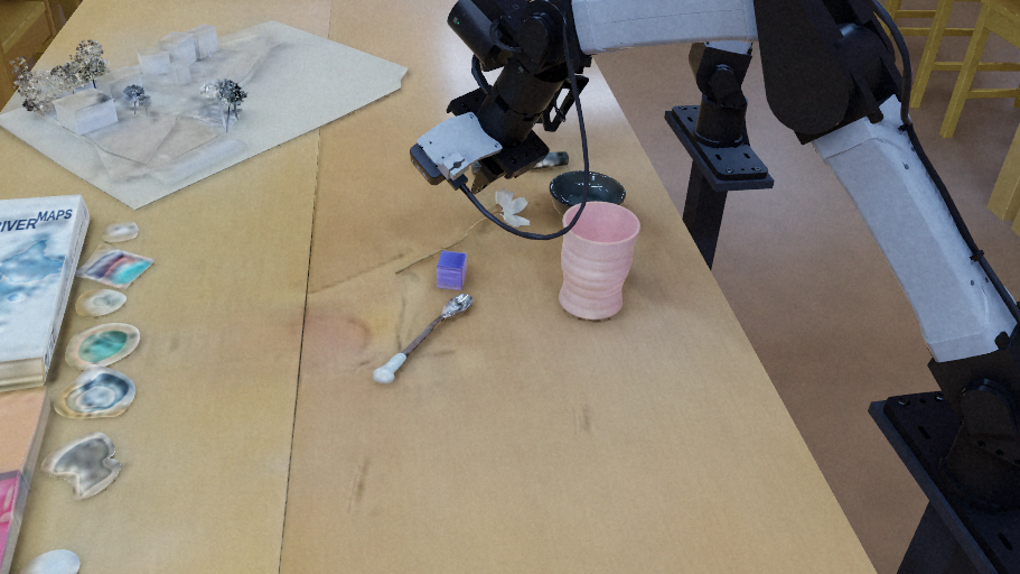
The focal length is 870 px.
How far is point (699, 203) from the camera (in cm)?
122.8
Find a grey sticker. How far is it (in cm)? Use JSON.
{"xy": [73, 461], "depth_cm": 70.4}
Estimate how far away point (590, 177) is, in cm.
107.9
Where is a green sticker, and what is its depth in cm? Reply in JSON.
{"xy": [101, 341], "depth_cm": 82.4}
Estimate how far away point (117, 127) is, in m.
1.16
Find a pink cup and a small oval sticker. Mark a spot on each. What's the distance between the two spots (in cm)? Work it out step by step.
Pink cup: at (602, 224), depth ≈ 90.2 cm
Small oval sticker: at (93, 301), depth ≈ 87.3 cm
Offset in the image plane ≈ 52.1 cm
Depth offset = 90.2 - 87.3 = 2.9 cm
Straight-line distance = √(offset in the image plane² + depth offset²) = √(52.1² + 2.9²) = 52.2 cm
